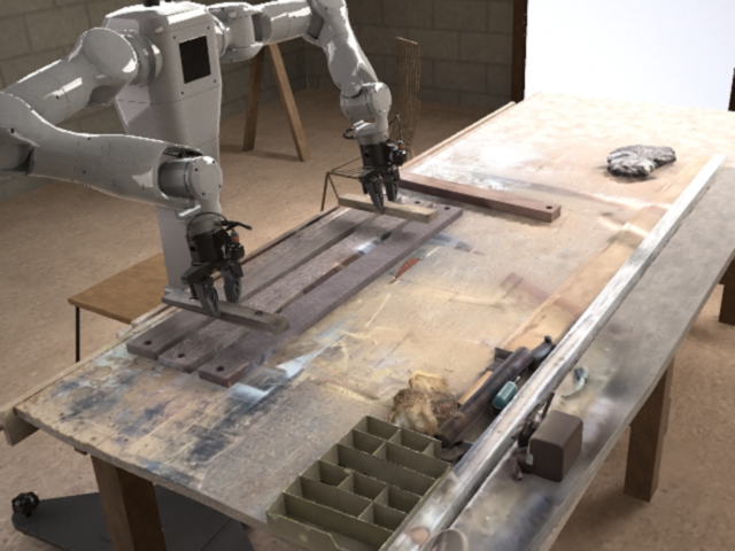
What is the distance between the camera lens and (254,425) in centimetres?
132.4

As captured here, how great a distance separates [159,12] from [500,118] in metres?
1.480

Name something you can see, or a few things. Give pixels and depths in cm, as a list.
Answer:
- long whitish strip (448, 497): 111.0 cm
- divided organizer tray (315, 524): 111.3 cm
- wooden slat (391, 206): 196.2 cm
- grey plank (252, 358): 146.9 cm

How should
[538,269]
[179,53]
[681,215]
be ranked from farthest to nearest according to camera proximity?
[681,215] → [538,269] → [179,53]

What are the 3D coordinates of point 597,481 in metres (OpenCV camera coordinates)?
(0.621, 0.556, 2.238)

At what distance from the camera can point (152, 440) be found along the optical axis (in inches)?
51.25

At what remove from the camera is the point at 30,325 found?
3.139 m

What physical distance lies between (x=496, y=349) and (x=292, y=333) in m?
0.379

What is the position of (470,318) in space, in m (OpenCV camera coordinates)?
(0.198, 0.083, 1.602)

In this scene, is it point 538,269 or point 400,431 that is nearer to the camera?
point 400,431

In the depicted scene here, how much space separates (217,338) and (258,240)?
223.8 centimetres

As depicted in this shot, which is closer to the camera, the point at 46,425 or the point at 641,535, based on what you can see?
the point at 46,425

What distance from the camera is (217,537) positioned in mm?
2005

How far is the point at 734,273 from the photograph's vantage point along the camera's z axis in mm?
2826

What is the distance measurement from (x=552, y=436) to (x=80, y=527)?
140.6 centimetres

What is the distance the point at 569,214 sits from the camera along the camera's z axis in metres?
2.048

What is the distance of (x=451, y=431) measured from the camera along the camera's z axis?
1237 millimetres

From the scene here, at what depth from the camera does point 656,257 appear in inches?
71.02
